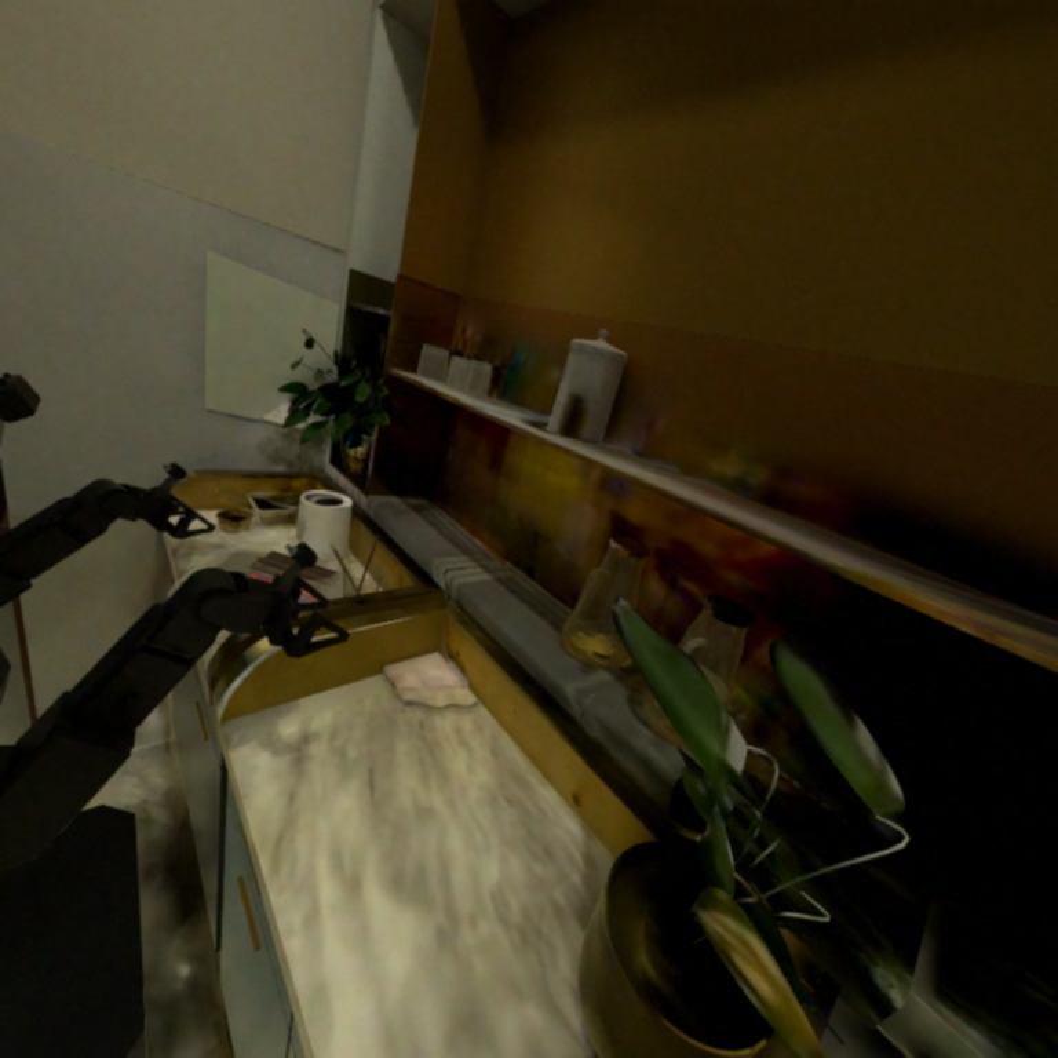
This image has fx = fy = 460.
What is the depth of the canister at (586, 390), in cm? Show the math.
Actual size ≈ 20.2 cm
Edges: (573, 439), (604, 330)
Size in the image = √((604 - 573)² + (439 - 330)²) = 113 px
Distance from the camera = focal length · actual size / size in the image = 460 · 20.2 / 113 = 82.2 cm
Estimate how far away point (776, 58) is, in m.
0.67
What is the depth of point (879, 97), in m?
0.58
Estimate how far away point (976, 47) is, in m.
0.52
